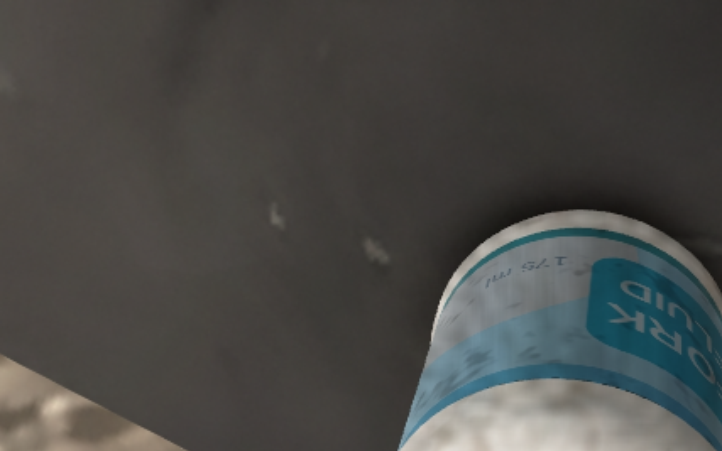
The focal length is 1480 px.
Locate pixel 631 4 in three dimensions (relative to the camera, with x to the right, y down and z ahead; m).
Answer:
(0.047, -0.038, 0.256)

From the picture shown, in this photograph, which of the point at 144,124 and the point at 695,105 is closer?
the point at 695,105

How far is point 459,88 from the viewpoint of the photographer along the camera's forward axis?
0.877 feet

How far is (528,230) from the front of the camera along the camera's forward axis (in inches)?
10.35

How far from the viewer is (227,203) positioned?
284 mm

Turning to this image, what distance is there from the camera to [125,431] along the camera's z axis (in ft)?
1.17

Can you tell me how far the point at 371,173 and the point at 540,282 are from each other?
4.9 centimetres

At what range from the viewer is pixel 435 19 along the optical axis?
263 millimetres

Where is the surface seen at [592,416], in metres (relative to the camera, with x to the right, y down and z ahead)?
(0.031, 0.026, 0.198)

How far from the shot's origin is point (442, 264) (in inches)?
11.06

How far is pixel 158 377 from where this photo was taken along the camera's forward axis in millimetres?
302

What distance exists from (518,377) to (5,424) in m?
0.19

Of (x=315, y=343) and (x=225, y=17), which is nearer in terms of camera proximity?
(x=225, y=17)

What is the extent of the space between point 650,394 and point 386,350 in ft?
0.29

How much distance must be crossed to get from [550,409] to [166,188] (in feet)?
0.37

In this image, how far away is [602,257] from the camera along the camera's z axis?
0.813 ft

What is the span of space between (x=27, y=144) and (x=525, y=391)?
0.415ft

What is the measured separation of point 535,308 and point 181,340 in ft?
0.30

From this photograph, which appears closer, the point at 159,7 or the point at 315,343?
the point at 159,7

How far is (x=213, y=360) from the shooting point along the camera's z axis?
298mm

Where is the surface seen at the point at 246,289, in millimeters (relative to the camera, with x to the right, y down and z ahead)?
(-23, 13, 291)
